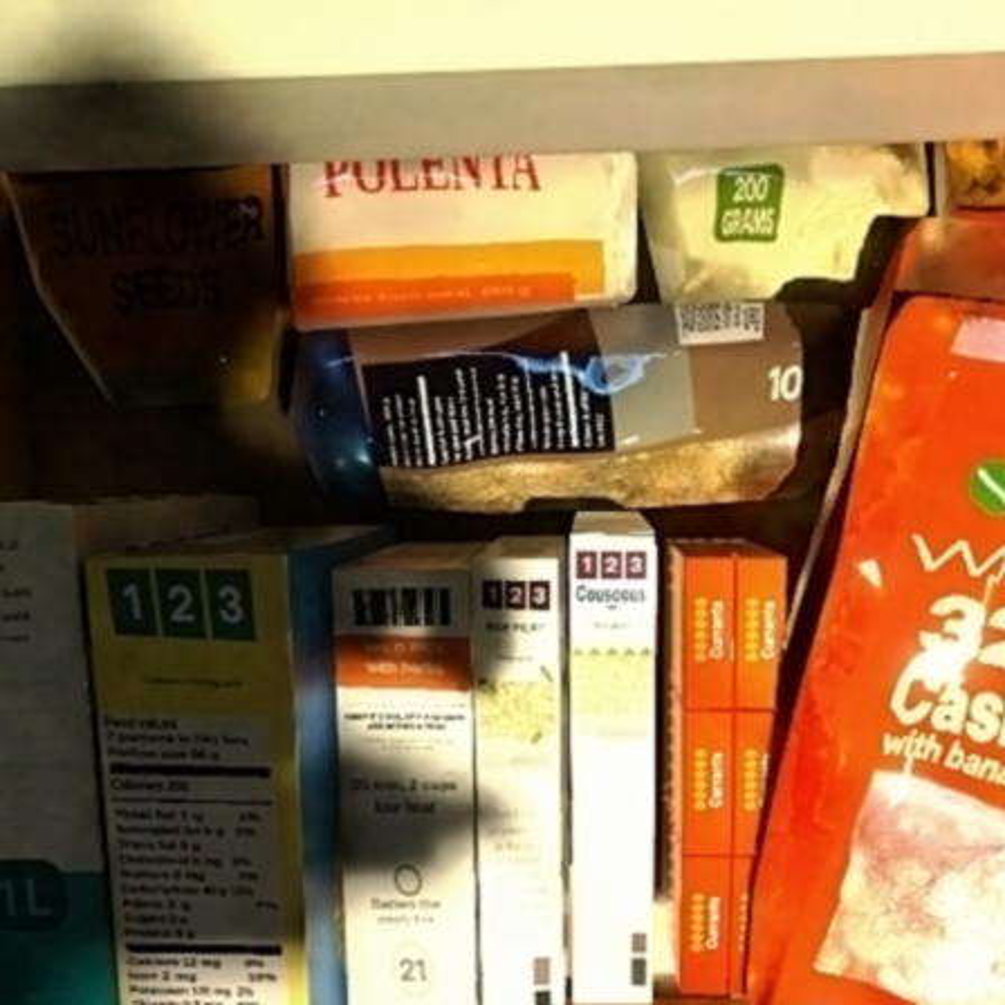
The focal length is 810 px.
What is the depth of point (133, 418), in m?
0.350
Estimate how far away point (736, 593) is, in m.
0.277
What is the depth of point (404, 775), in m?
0.264
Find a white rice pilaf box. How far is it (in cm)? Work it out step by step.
Location: (530, 597)
Edges: (475, 782), (567, 781)
Apparent size = √((567 − 475)² + (782 − 781)²) = 92 px
Actual size ≈ 3.2 cm
Distance = focal length × actual size ÷ apparent size = 810 × 3.2 ÷ 92 = 28.2 cm
